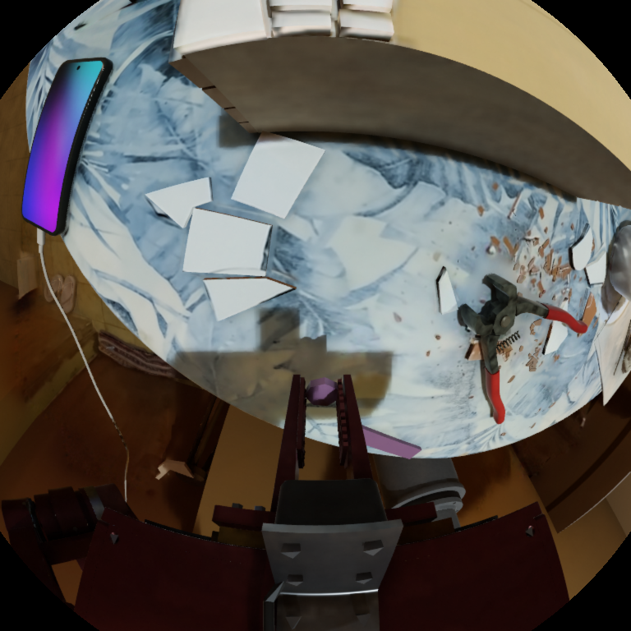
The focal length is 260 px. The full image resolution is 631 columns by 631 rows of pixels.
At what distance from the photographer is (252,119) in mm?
104

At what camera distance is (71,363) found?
2.798 feet

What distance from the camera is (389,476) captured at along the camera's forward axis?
0.415 meters

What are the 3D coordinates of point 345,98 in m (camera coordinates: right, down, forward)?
(0.012, -0.084, 0.077)

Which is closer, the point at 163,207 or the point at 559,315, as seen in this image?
the point at 163,207

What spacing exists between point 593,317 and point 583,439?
0.956 metres

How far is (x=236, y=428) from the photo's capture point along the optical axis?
2.557 feet

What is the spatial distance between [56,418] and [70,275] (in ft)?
2.195

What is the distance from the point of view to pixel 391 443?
0.244 meters

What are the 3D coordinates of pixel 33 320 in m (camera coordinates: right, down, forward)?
(-1.422, 0.027, 0.776)

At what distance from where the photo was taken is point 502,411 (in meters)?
0.215

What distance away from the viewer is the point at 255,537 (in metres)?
0.061

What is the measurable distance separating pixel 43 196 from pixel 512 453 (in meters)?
1.641

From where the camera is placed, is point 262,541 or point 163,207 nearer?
point 262,541

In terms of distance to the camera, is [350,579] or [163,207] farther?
[163,207]

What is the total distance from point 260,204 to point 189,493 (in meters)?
0.959

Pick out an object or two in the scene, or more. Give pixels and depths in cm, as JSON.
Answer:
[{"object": "striped floor rug", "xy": [117, 352], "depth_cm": 104.4}, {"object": "white tile", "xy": [186, 202], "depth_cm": 14.4}, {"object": "phone", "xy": [54, 182], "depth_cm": 11.8}, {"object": "red handled tile nippers", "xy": [493, 324], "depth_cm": 17.0}]

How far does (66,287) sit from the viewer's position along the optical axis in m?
0.897
